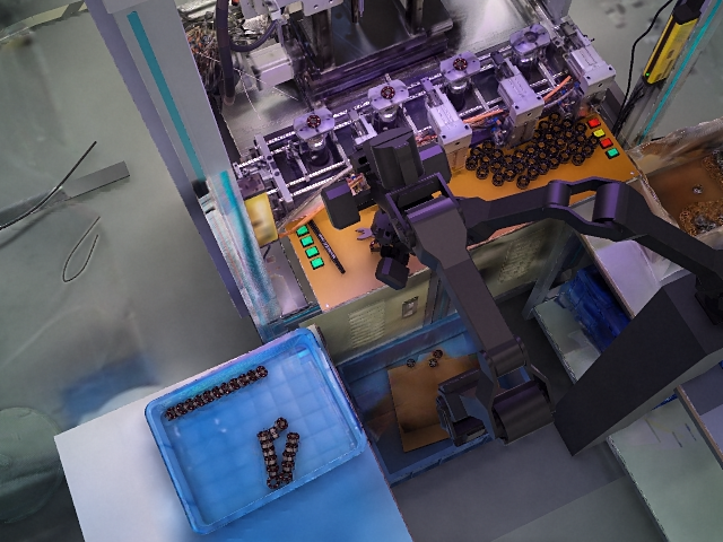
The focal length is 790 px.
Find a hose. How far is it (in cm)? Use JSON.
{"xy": [221, 35], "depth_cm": 147.0}
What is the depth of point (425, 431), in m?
2.308
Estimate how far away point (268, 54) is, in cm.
179.9
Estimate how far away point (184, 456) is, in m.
1.624
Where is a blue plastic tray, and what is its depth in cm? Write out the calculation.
Position in the image: (205, 469)
Endpoints: (168, 472), (341, 386)
Span in the image = sqrt((341 - 168)**2 + (472 - 386)**2) = 193 px
True span ~ 38.3 cm
Depth = focal length * true span / span in the image = 790 * 38.3 / 193 = 156.8 cm
